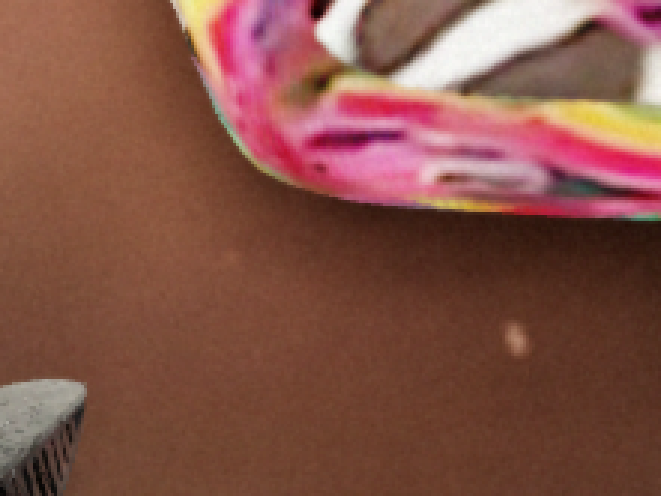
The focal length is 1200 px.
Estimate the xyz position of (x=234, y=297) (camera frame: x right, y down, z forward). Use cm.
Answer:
(-2.3, 1.2, 30.1)

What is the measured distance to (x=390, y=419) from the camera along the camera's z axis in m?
0.283

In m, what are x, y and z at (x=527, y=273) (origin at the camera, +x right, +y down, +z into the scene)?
(0.046, 0.006, 0.278)

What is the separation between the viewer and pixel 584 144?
230 mm

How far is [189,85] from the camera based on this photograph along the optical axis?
315mm

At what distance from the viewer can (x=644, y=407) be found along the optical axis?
26.5 cm

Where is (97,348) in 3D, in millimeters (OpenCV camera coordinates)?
(-57, 24, 310)

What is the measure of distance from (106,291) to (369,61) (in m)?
0.104

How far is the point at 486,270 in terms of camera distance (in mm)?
282

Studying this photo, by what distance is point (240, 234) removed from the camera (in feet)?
0.995

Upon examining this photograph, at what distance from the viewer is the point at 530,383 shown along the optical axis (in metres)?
0.274

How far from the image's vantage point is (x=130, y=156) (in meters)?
0.317

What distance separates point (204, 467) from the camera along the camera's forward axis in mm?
296

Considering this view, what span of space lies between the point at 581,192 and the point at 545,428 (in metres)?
0.064
